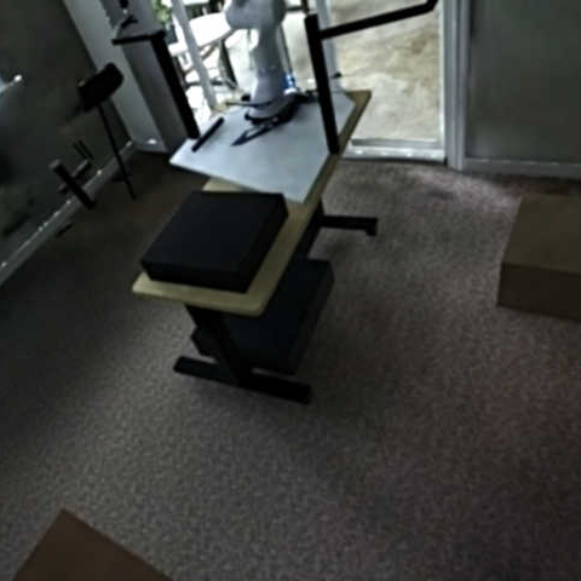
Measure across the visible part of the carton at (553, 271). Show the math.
Actual span ≈ 46.7 cm
Opposite edges: (546, 315), (568, 196)
Span in the image = √((568 − 546)² + (315 − 196)²) = 121 px
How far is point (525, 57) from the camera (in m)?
2.076
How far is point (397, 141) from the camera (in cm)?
280.0
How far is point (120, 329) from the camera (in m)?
2.517
